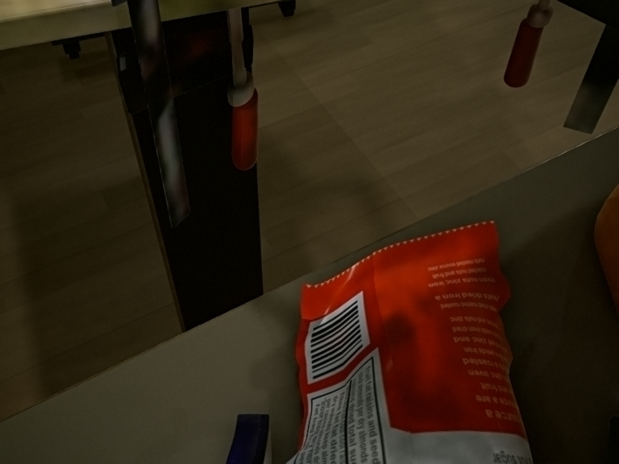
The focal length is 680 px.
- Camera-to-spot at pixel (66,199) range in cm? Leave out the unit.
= 138.6
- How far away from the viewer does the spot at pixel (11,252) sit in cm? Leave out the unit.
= 130.6
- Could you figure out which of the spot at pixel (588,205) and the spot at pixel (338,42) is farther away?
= spot at pixel (338,42)
